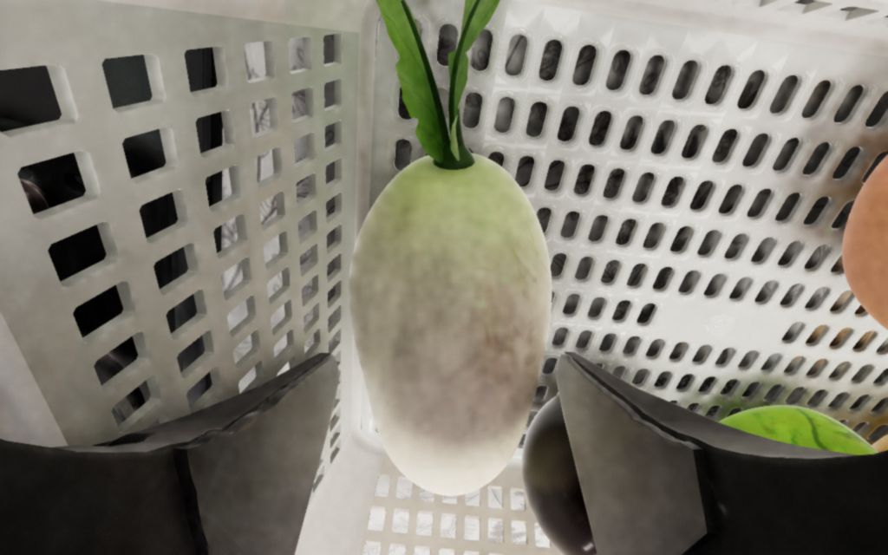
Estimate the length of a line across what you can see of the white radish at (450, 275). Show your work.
True size ≈ 12.9 cm
Edges: (450, 53), (450, 495)
Size in pixels = 495 - 53 = 442 px
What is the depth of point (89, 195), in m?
0.063
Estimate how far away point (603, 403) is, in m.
0.108
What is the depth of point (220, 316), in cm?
9.6
